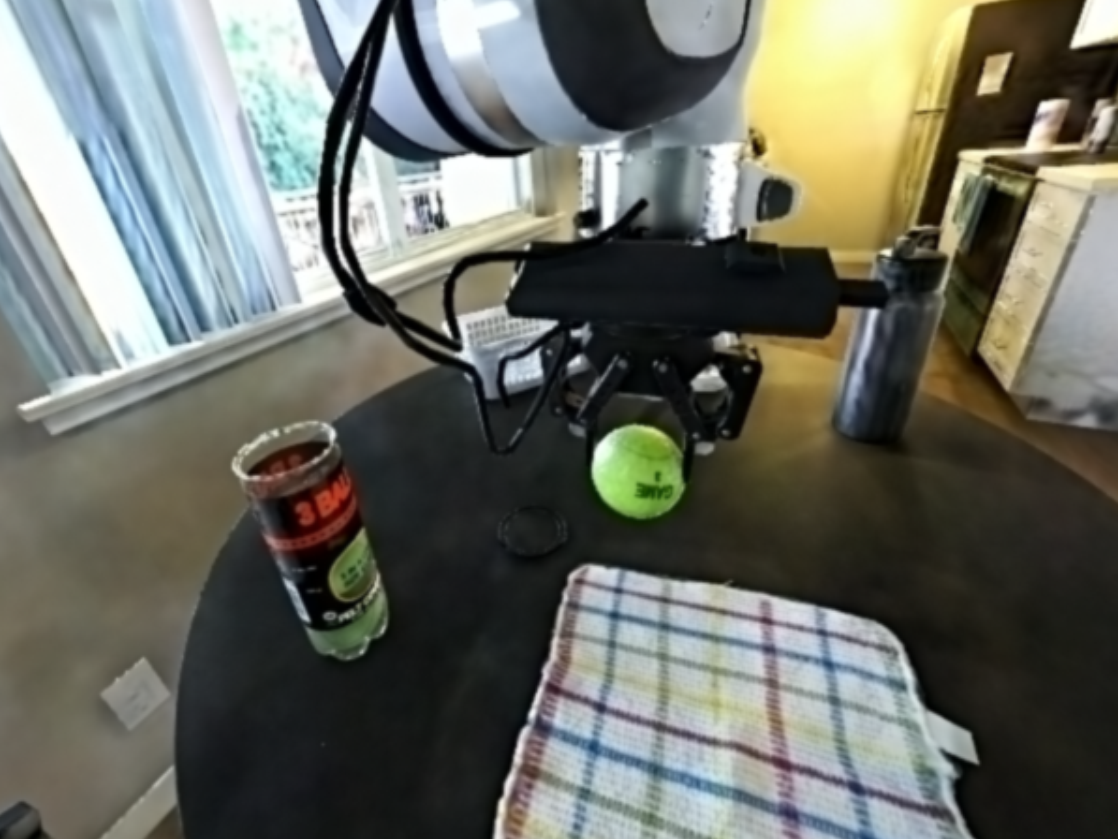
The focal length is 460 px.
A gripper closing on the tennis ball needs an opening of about 6.4 centimeters.
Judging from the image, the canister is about 20.9 centimeters long.
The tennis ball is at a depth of 32.3 centimeters.
